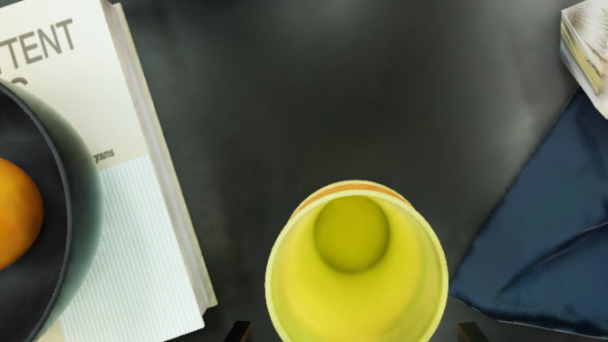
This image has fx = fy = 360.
> What is the remaining forward travel for the fingers to reach the yellow cup seen at (x=338, y=298) (millimeters)? Just the number.
37
> Robot, is the surface at (x=333, y=139) under 280 mm from your finger tips? Answer yes or no.
Yes
> the surface at (x=361, y=51) relative to the jaws, all three axes please
In millimeters, please. Just the number. Positive means right and down and forward.
(+8, -158, +104)
> How far are the pincers' tips from the surface at (x=149, y=313) (millimeters)? Just the number.
149
